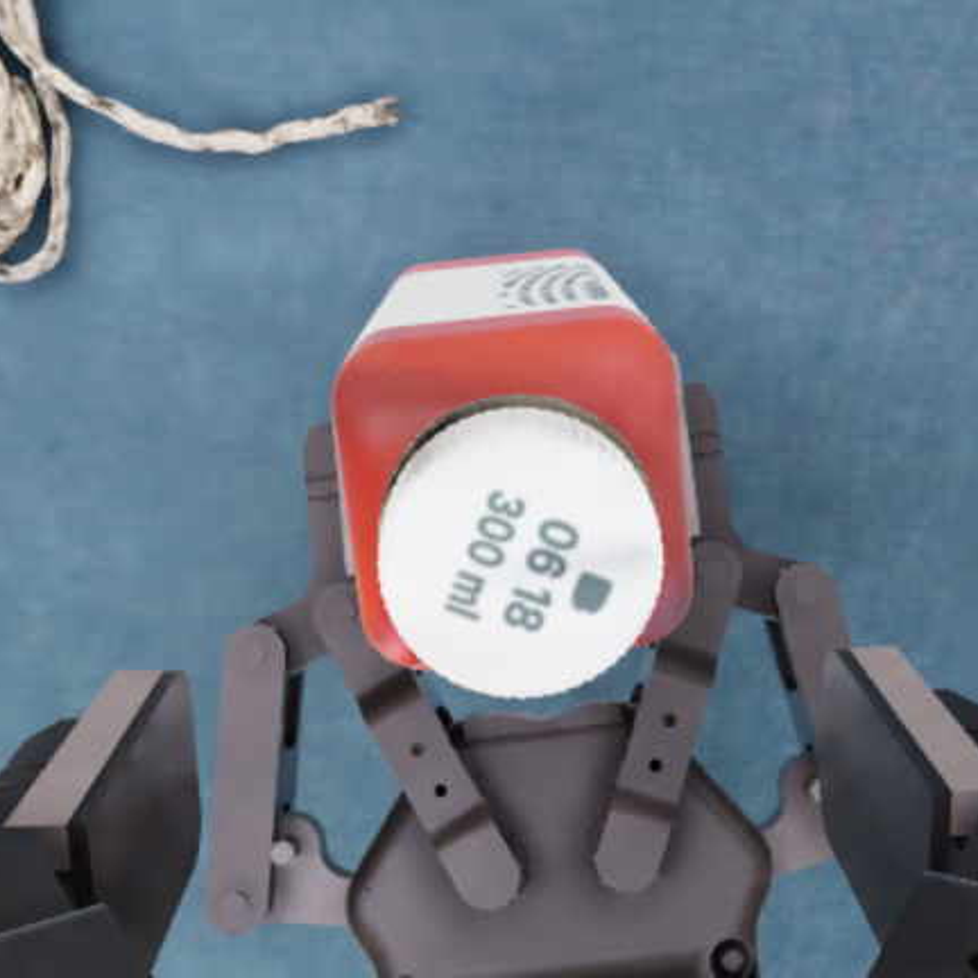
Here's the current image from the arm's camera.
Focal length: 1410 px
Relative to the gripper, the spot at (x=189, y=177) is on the left.
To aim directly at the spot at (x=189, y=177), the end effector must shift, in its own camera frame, up.
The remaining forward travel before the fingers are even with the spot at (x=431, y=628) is 0.05m.
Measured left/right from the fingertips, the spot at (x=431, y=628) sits 0.01m left.
